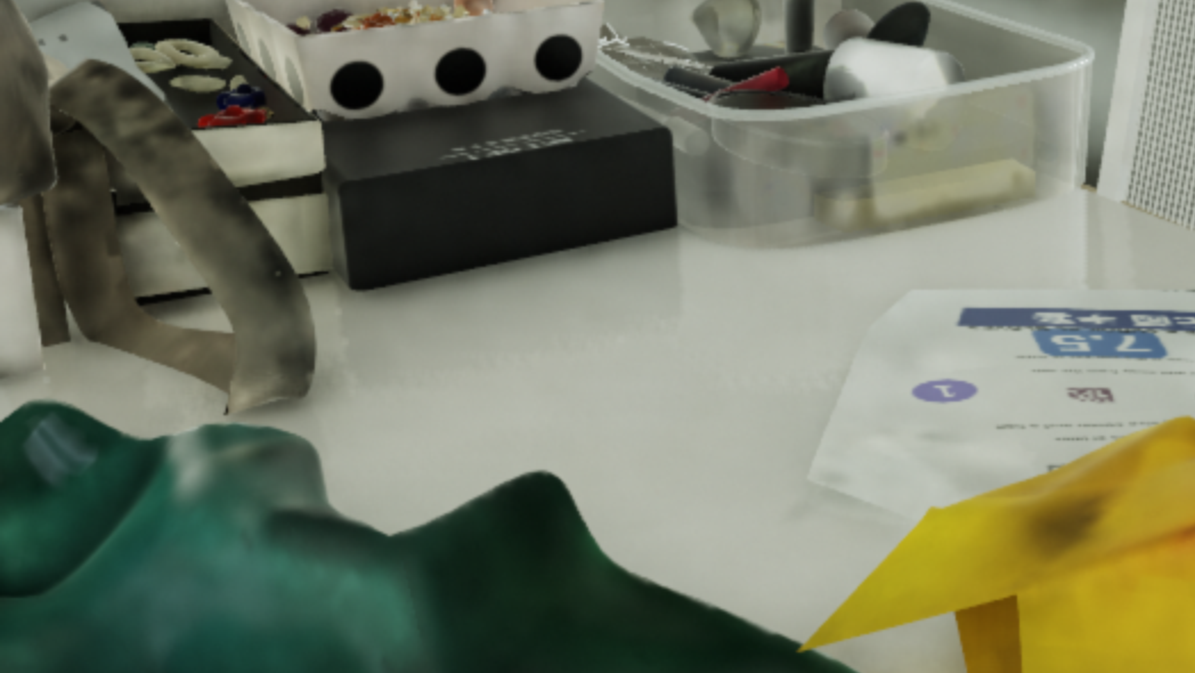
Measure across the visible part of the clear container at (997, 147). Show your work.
Physical size ≈ 14.6 cm
Edges: (673, 135), (1094, 58)
Size in the image = √((1094 − 673)² + (135 − 58)²) = 428 px
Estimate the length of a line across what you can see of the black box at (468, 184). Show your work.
Physical size ≈ 11.3 cm
Edges: (328, 206), (674, 152)
Size in the image = √((674 − 328)² + (206 − 152)²) = 350 px
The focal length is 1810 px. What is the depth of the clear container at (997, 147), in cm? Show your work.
Depth = focal length × physical size / size in the image = 1810 × 14.6 / 428 = 61.7 cm
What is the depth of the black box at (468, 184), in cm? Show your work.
Depth = focal length × physical size / size in the image = 1810 × 11.3 / 350 = 58.4 cm
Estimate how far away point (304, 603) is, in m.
0.326
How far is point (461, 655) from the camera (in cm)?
31.4
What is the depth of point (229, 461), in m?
0.369
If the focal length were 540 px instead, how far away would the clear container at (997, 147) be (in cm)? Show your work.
Depth = focal length × physical size / size in the image = 540 × 14.6 / 428 = 18.4 cm
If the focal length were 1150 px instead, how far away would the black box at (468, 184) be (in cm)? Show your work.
Depth = focal length × physical size / size in the image = 1150 × 11.3 / 350 = 37.1 cm
